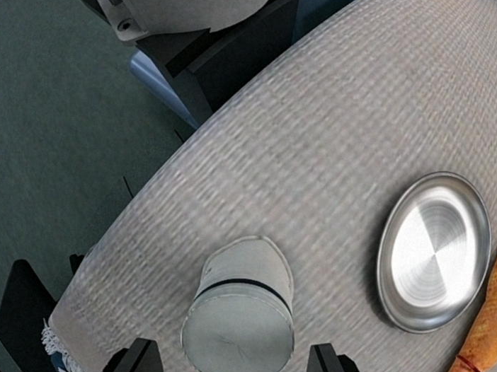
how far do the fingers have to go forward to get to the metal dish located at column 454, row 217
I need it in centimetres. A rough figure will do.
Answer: About 10 cm.
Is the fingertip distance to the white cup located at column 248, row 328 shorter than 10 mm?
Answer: No.
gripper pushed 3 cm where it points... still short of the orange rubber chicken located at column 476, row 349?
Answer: Yes.
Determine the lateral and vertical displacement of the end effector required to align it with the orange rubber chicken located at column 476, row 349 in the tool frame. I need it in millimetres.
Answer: Go 223 mm right and 89 mm down.
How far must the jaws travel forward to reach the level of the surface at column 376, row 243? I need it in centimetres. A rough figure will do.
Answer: The surface at column 376, row 243 is 10 cm ahead.
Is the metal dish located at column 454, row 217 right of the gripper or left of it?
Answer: It's right for the metal dish located at column 454, row 217.
